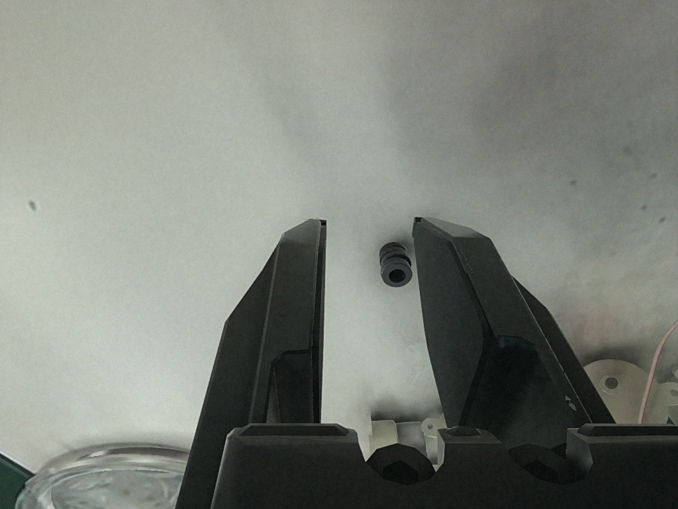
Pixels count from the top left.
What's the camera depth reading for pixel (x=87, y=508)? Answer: Looks like 23.9 centimetres.
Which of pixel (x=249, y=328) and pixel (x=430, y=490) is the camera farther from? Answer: Looks like pixel (x=249, y=328).
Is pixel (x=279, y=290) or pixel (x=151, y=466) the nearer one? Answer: Pixel (x=279, y=290), by the look of it.
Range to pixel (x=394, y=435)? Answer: 17.9 centimetres.
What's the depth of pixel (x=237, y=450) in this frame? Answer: The depth is 2.9 centimetres.
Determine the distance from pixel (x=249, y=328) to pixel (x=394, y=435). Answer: approx 13.3 centimetres
